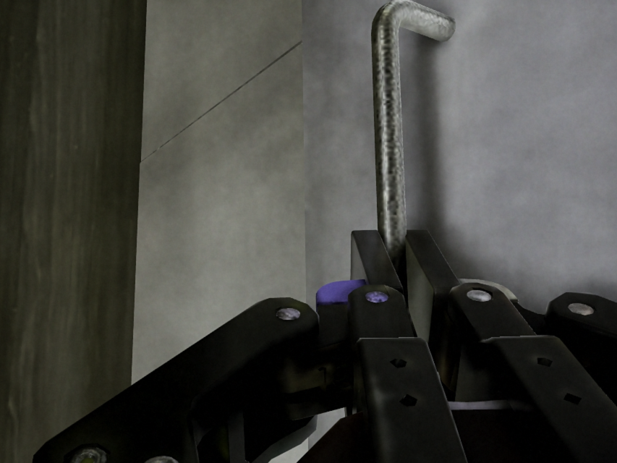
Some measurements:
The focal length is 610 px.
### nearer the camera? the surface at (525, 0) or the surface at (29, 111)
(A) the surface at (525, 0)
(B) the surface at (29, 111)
A

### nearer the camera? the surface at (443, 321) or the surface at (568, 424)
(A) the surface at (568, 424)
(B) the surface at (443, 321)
A

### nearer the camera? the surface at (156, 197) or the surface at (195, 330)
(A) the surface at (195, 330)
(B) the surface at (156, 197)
A

